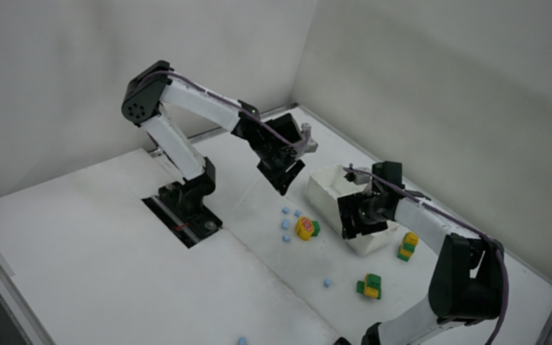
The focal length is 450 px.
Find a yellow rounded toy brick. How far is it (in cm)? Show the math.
Pixel: (305, 225)
Edges: (300, 238), (309, 218)
Size in pixels = √((309 - 300)² + (238 - 218)²) = 22 px
Real size ≈ 6.4 cm
Depth = focal length · real size / size in pixels = 450 · 6.4 / 22 = 130.9 cm
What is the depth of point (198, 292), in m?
1.044
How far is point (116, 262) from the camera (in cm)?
104.8
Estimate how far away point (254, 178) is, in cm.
141.6
